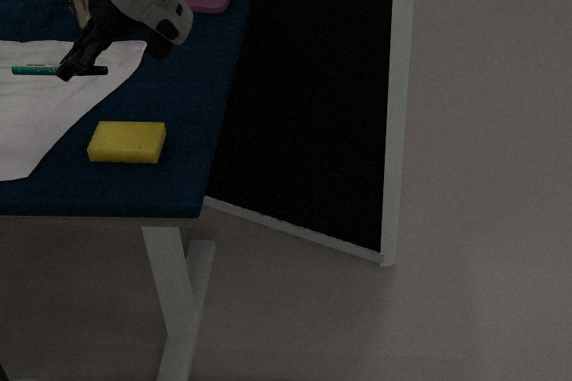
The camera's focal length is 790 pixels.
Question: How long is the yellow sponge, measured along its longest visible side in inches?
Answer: The real-world length of the yellow sponge comes to approximately 4.2 inches.

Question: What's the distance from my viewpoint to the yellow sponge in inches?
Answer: In camera coordinates, the yellow sponge has a depth of 46.8 inches.

